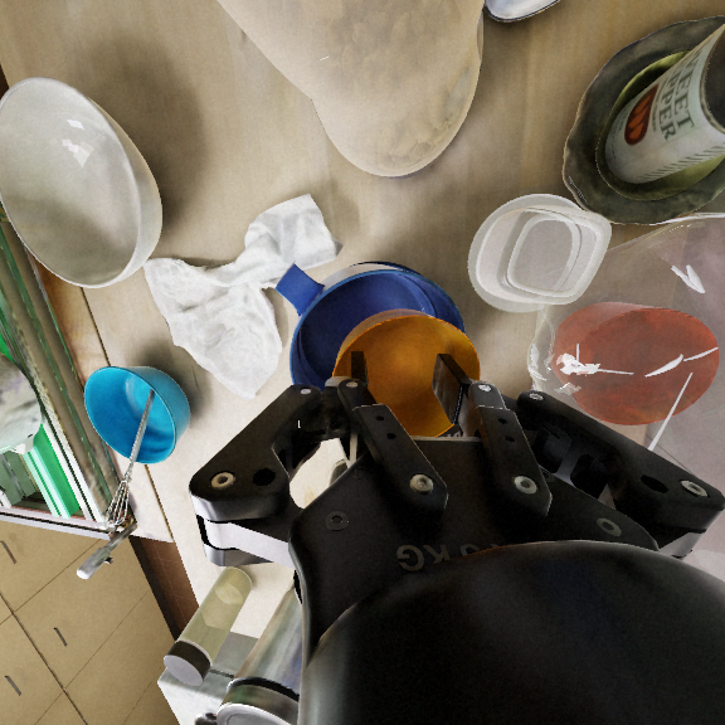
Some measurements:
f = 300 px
breadth of the little tub (cm): 7.8
the spice jar seen at x=199, y=633 width estimate (cm): 4.7
sensor-to-white crumpled cloth distance (cm): 29.0
camera range to the grey bowl (cm): 26.4
camera depth of the dark capped jar seen at x=650, y=135 (cm): 14.0
